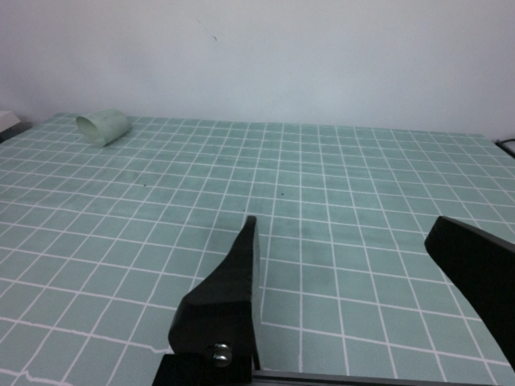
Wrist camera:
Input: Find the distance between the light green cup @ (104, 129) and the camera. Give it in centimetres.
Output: 45.4 cm
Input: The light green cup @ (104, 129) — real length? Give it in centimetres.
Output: 10.5 cm
